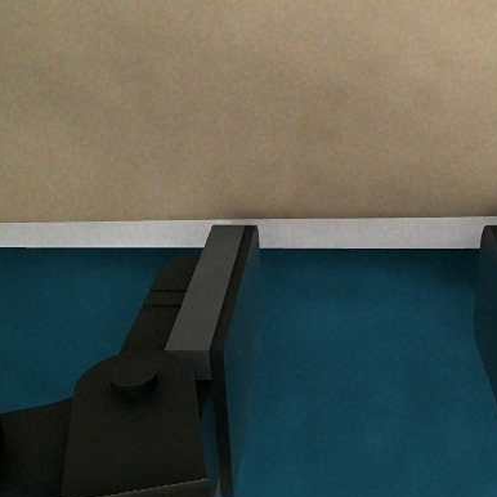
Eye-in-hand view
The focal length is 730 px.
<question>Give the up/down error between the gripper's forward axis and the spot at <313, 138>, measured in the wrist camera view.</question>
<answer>up by 2.4 centimeters</answer>
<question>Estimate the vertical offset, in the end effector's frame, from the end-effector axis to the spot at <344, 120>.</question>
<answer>up by 2.7 centimeters</answer>
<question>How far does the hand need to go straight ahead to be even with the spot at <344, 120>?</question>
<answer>0.5 centimeters</answer>
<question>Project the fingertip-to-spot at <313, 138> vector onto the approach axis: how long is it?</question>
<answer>0.6 centimeters</answer>
